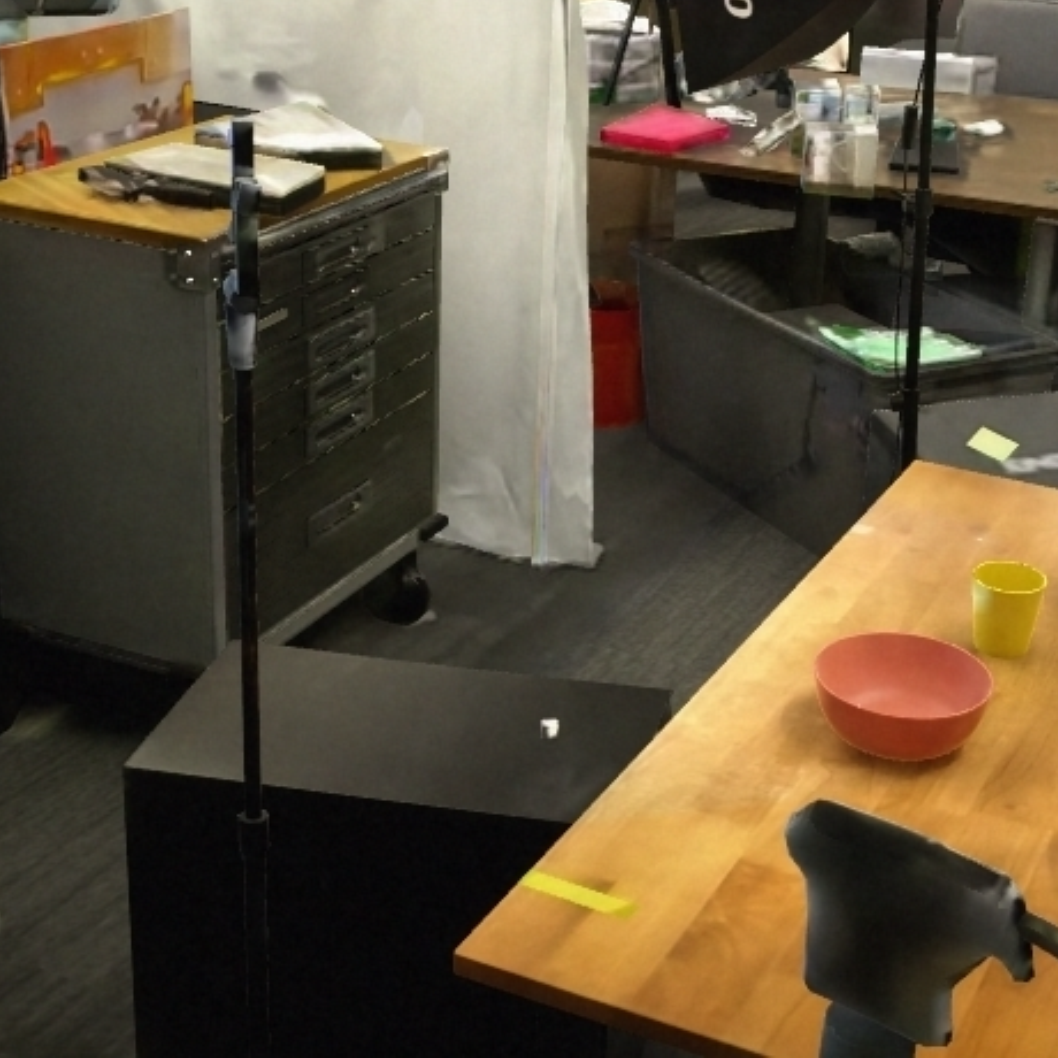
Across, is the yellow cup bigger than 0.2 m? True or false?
False
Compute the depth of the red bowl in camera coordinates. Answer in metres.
Approx. 1.89 m
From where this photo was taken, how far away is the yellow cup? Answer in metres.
Approx. 1.98 m
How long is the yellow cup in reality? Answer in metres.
Approx. 0.11 m
